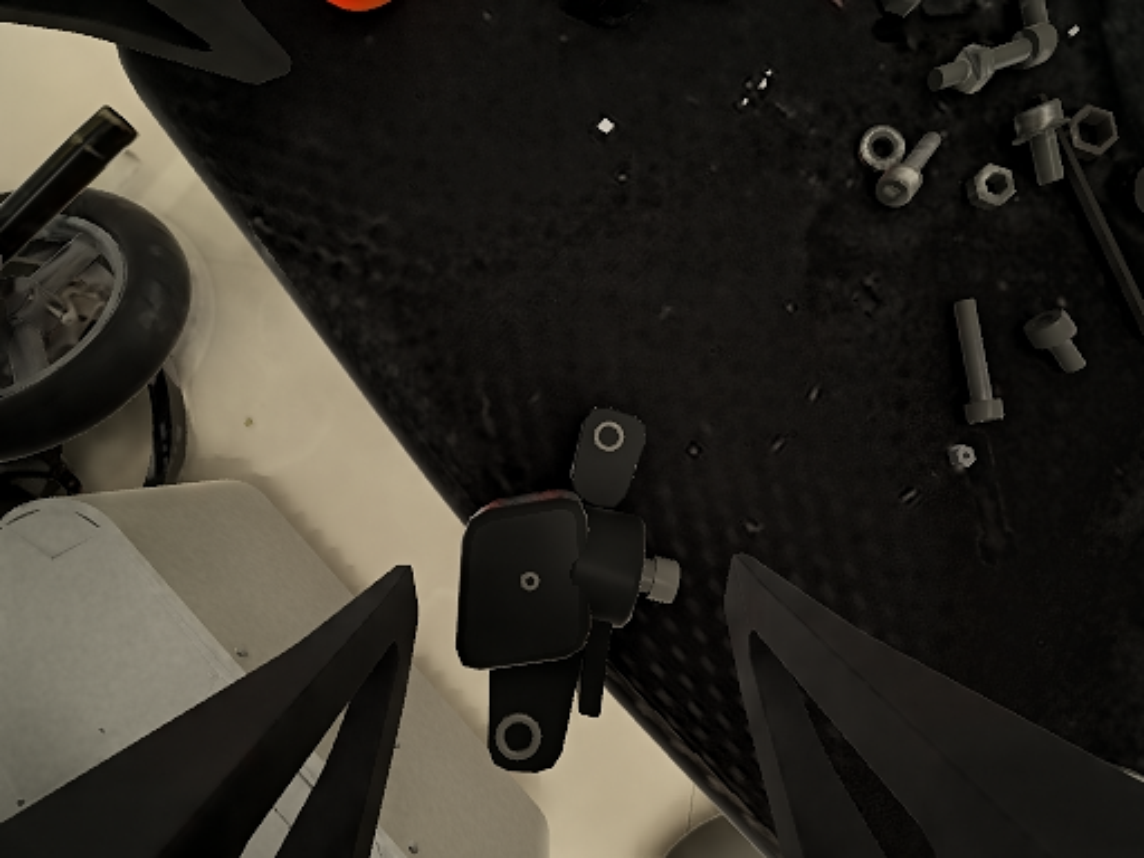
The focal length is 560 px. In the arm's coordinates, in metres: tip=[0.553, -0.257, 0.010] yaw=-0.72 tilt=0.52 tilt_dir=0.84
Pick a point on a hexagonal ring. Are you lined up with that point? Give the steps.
Hexagonal ring: at (1087, 150)
Spot straight below the gripper: (570, 574)
Error right in the image ~ 0.143 m
Error up in the image ~ 0.108 m
Image right, in the arm's axes = (cos(yaw), sin(yaw)) = (cos(-0.72), sin(-0.72)) = (0.752, -0.659)
Image up, in the arm's axes = (-sin(yaw), cos(yaw)) = (0.659, 0.752)
Move = error right * image right + error up * image up = 0.143 * (0.752, -0.659) + 0.108 * (0.659, 0.752) = (0.179, -0.013) m
New position = tip + move = (0.553, -0.257) + (0.179, -0.013) = (0.732, -0.270) m
Distance to move = sqrt(0.179**2 + (-0.013)**2) = 0.179 m
Lined up (within 0.02 m)? 0.179 >= 0.02, so no
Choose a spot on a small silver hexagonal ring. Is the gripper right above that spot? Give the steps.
Small silver hexagonal ring: at (997, 173)
Spot straight below the gripper: (570, 574)
Error right in the image ~ 0.117 m
Error up in the image ~ 0.101 m
Image right, in the arm's axes = (cos(yaw), sin(yaw)) = (cos(-0.72), sin(-0.72)) = (0.752, -0.659)
Image up, in the arm's axes = (-sin(yaw), cos(yaw)) = (0.659, 0.752)
Move = error right * image right + error up * image up = 0.117 * (0.752, -0.659) + 0.101 * (0.659, 0.752) = (0.155, -0.001) m
New position = tip + move = (0.553, -0.257) + (0.155, -0.001) = (0.708, -0.258) m
Distance to move = sqrt(0.155**2 + (-0.001)**2) = 0.155 m
Lined up (within 0.02 m)? 0.155 >= 0.02, so no
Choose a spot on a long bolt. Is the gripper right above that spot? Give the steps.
Long bolt: at (979, 374)
Spot straight below the gripper: (570, 574)
Error right in the image ~ 0.109 m
Error up in the image ~ 0.047 m
Image right, in the arm's axes = (cos(yaw), sin(yaw)) = (cos(-0.72), sin(-0.72)) = (0.752, -0.659)
Image up, in the arm's axes = (-sin(yaw), cos(yaw)) = (0.659, 0.752)
Move = error right * image right + error up * image up = 0.109 * (0.752, -0.659) + 0.047 * (0.659, 0.752) = (0.113, -0.036) m
New position = tip + move = (0.553, -0.257) + (0.113, -0.036) = (0.666, -0.293) m
Distance to move = sqrt(0.113**2 + (-0.036)**2) = 0.119 m
Lined up (within 0.02 m)? 0.119 >= 0.02, so no
